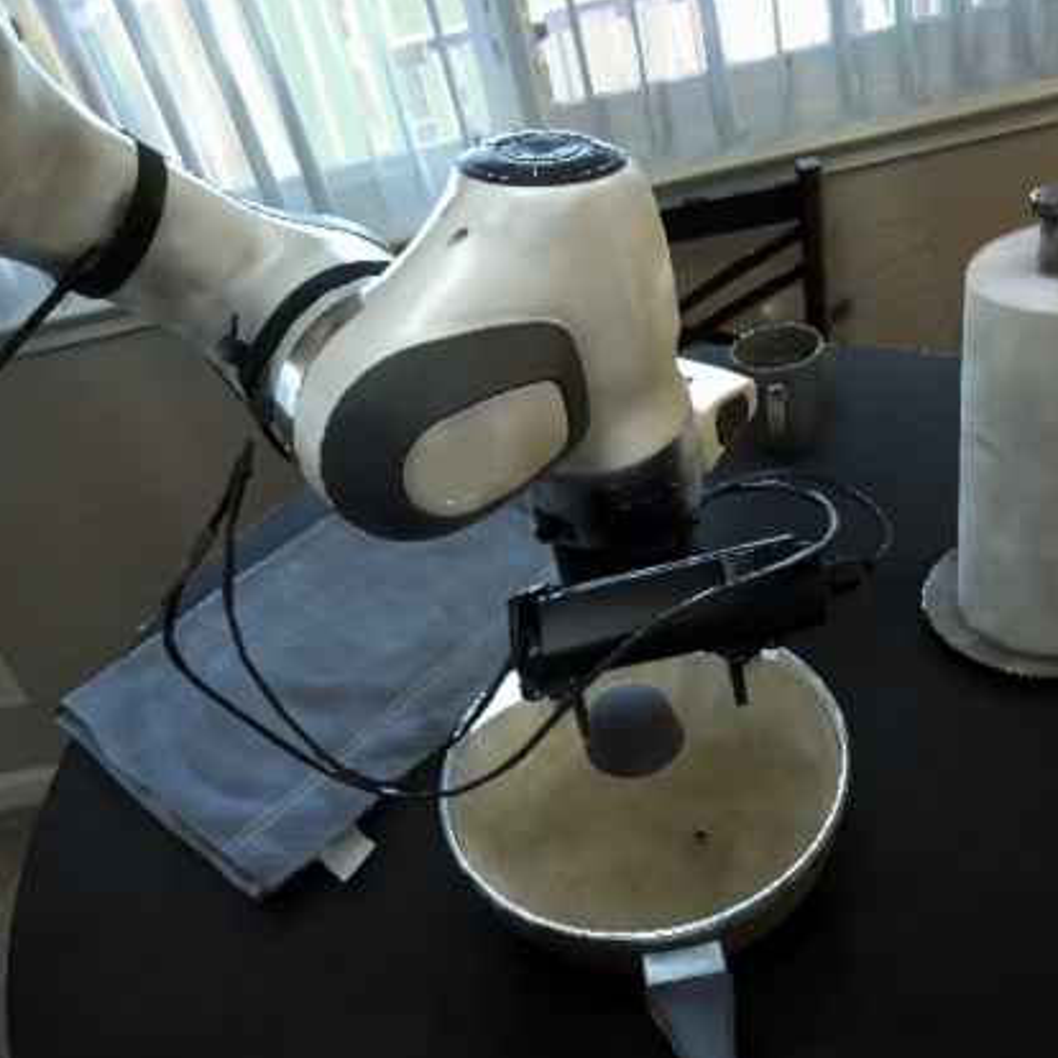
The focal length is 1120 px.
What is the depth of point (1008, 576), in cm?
77.7
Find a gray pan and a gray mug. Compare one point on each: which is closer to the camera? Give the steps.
Gray pan: at (691, 1018), depth ≈ 58.7 cm
Gray mug: at (801, 420), depth ≈ 105.3 cm
Compare the depths: 58.7 < 105.3
Closer: gray pan
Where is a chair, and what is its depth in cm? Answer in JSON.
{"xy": [790, 203], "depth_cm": 134.2}
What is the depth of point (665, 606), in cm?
48.0
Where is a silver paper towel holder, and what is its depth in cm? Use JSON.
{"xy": [982, 660], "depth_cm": 81.2}
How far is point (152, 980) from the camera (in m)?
0.760
